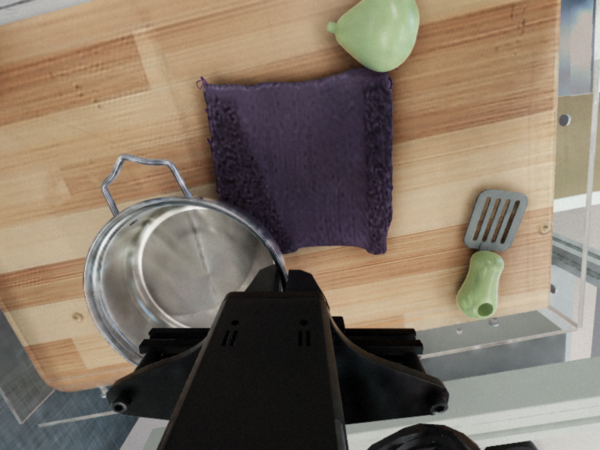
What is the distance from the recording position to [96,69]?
0.557 ft

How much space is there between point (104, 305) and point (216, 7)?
16.5cm

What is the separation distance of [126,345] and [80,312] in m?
0.098

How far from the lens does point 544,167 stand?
183 mm

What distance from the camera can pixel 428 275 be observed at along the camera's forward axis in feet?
0.674

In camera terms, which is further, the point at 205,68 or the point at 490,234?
the point at 490,234

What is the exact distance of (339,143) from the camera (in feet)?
0.553

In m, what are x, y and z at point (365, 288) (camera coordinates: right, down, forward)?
(0.046, 0.045, 0.209)

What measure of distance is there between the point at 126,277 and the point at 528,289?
0.259m

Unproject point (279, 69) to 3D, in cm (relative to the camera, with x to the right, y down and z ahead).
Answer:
(-1.2, -8.8, 16.8)

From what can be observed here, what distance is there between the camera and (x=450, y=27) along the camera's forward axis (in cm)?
16.1

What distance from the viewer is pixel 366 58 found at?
5.73 inches

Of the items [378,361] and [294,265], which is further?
[294,265]

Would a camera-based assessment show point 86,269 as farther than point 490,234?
No

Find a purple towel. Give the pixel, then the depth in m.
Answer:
(300, 162), 0.172 m

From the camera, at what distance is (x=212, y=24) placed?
0.162 meters

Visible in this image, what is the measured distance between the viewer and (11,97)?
0.573 feet

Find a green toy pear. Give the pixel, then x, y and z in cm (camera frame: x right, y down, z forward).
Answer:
(393, 29), at (4.2, -8.8, 13.3)

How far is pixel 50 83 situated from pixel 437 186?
239mm
